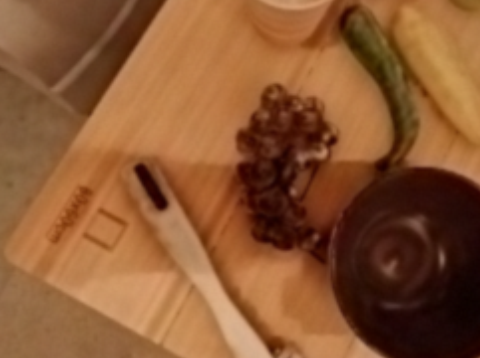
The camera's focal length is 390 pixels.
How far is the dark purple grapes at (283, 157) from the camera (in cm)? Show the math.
Real span ≈ 13.1 cm
Opposite edges: (274, 246), (291, 95)
Span in the image = sqrt((291 - 274)^2 + (246 - 95)^2) = 152 px
Depth = focal length * real span / span in the image = 390 * 13.1 / 152 = 33.6 cm
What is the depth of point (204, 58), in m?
0.364
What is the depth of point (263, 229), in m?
0.324
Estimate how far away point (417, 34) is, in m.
0.339
